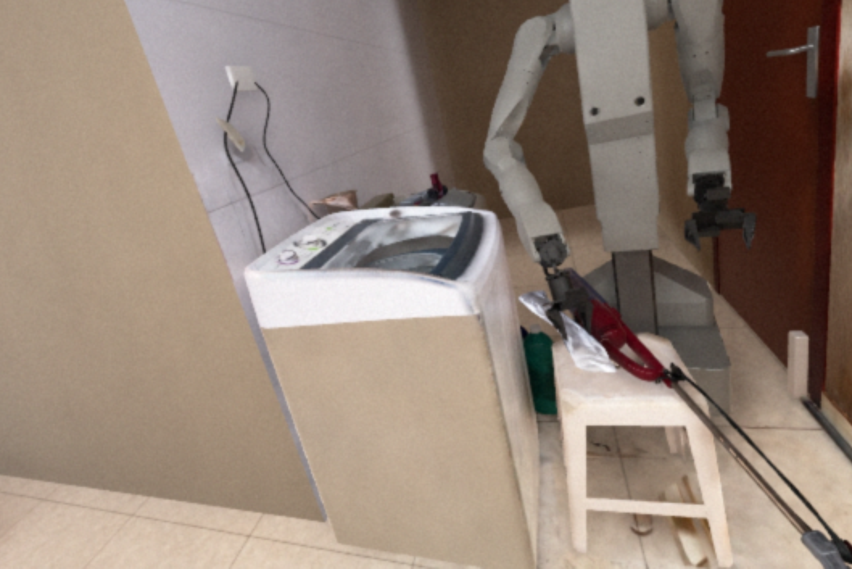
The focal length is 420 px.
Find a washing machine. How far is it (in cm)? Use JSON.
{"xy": [403, 369], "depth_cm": 101.8}
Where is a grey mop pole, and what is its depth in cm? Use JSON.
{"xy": [801, 374], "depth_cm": 142.0}
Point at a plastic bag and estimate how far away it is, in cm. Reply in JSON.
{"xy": [599, 361], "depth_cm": 90.2}
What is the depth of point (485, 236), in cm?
120.7
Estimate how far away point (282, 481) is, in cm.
148.1
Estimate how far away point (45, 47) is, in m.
1.15
